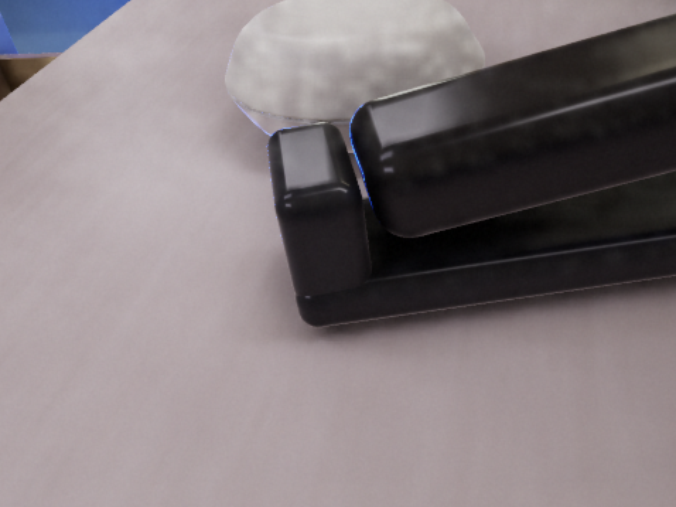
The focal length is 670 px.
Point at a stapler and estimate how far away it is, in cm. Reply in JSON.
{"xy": [505, 169], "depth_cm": 8.6}
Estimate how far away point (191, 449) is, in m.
0.087
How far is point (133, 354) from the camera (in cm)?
10.2
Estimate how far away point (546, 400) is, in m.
0.085
